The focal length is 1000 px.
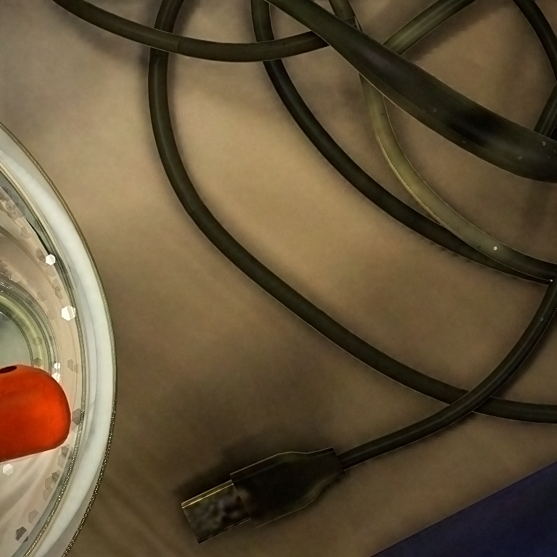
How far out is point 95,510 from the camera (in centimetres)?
27.1

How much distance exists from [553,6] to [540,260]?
0.241 feet

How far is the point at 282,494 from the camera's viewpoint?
0.867 feet

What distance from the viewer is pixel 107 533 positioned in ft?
0.889

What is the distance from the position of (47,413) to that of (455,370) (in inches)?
5.86

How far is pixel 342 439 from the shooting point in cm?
27.4

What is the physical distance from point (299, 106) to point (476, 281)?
68mm

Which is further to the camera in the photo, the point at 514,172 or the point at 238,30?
the point at 238,30

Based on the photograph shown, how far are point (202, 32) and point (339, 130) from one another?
46mm

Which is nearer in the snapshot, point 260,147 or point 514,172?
point 514,172

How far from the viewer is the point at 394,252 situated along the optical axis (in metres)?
0.277

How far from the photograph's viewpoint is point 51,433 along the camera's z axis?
154mm

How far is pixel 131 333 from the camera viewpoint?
0.896 feet

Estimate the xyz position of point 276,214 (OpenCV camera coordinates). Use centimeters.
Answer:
(-0.1, -1.8, 27.6)

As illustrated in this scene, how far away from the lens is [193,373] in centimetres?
27.3

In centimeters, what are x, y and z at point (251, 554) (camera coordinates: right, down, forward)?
(-0.7, 7.5, 27.2)

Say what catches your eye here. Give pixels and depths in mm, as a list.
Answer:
- tangled black cables (443, 105): 222 mm
